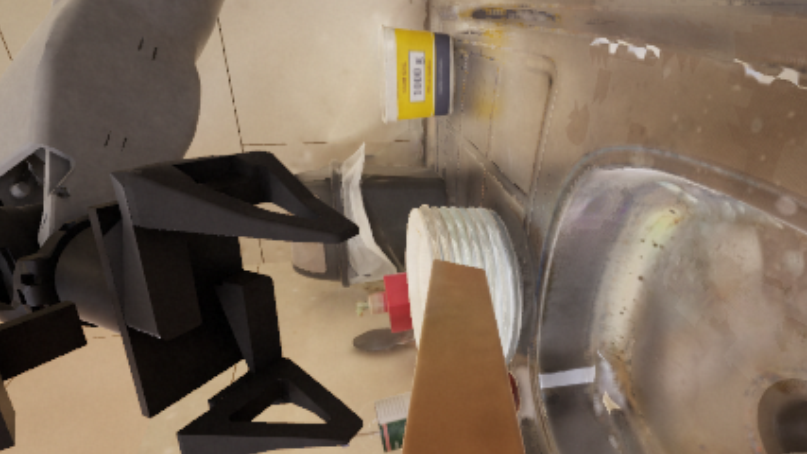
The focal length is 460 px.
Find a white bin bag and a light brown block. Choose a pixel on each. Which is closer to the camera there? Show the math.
White bin bag: pixel (369, 256), depth ≈ 85.7 cm
Light brown block: pixel (448, 424), depth ≈ 7.1 cm
Compare the depths: 7.1 < 85.7
Closer: light brown block
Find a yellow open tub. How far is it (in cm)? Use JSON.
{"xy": [407, 78], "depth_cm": 73.0}
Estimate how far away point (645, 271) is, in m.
0.458
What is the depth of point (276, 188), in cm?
20.1
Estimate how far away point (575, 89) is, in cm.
38.7
